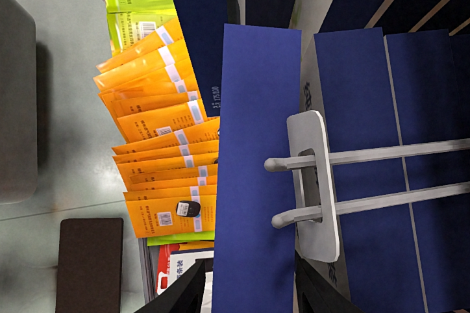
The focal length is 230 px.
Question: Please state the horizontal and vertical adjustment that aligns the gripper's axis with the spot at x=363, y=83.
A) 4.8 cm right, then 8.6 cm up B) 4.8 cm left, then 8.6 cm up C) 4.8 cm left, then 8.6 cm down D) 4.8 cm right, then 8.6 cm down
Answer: A)

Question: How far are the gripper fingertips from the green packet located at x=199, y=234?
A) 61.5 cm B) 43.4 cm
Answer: B)

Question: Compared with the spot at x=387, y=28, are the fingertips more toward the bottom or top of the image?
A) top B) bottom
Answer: B)

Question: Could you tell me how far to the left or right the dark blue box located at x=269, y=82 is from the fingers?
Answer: 0.8 cm right.

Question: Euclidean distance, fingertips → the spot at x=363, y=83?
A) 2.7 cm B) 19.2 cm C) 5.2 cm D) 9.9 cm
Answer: D)

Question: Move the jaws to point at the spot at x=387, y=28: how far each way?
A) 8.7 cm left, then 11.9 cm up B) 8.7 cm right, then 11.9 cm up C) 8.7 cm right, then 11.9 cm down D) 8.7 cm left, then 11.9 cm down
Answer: B)

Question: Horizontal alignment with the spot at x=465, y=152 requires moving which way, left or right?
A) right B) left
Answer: A)

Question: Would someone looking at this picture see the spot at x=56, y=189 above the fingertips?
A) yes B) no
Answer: A)

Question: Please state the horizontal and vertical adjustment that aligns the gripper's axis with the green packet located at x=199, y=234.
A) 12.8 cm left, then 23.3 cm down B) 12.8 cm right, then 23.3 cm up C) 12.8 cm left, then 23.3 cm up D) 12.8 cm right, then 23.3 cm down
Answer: A)

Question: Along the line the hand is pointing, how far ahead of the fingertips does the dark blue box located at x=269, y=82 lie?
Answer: 1.1 cm.

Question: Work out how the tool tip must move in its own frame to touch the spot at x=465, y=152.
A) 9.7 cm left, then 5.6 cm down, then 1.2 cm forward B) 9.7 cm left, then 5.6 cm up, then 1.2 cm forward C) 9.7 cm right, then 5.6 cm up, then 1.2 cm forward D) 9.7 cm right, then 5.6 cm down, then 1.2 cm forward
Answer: C)

